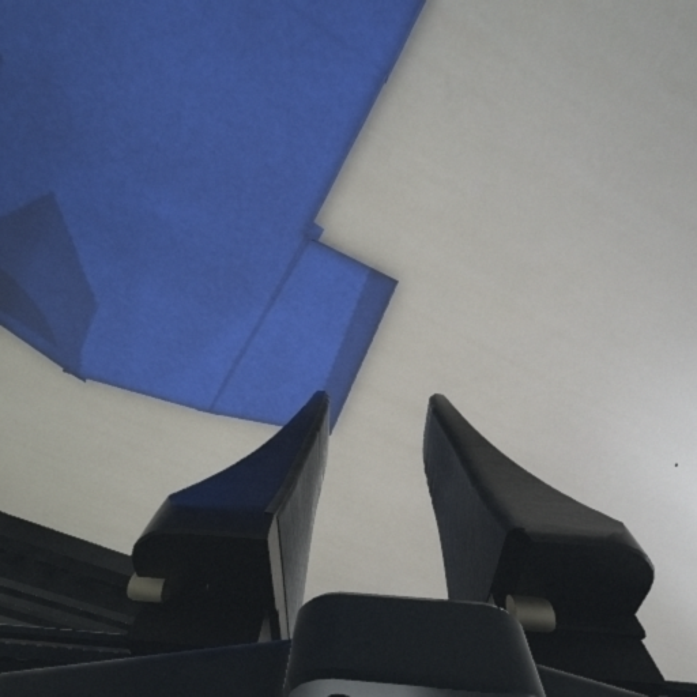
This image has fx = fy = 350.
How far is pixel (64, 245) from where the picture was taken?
17.0 cm
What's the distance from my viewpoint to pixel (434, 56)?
14.7 cm
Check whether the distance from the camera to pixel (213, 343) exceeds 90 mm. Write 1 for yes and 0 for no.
1
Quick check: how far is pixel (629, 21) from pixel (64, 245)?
26.8 cm
